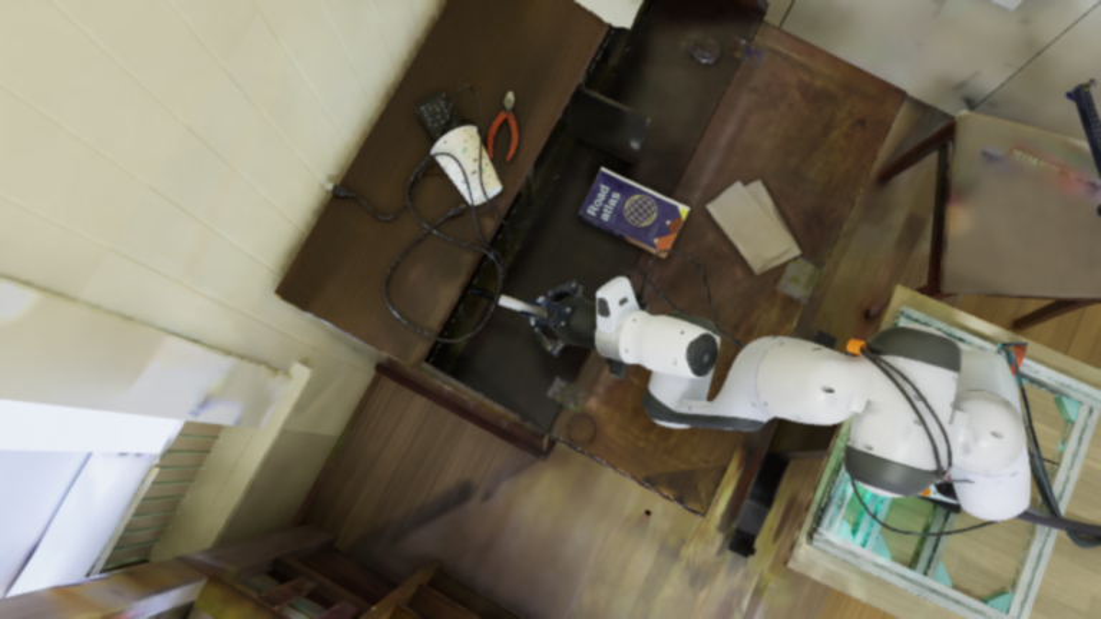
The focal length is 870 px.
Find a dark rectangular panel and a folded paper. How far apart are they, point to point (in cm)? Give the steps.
Dark rectangular panel: at (608, 132), depth ≈ 164.8 cm
Folded paper: at (746, 221), depth ≈ 172.6 cm
Gap in the image plane ≈ 32.1 cm
Depth gap = 172.6 - 164.8 = 7.8 cm
Distance = √(gap in the image plane² + depth gap²) = √(32.1² + 7.8²) = 33.0 cm
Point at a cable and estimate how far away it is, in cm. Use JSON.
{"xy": [455, 211], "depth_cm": 144.5}
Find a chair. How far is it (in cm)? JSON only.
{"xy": [999, 207], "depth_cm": 207.7}
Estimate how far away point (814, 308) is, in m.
2.51
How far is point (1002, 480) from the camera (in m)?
1.24
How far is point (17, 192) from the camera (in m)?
0.82
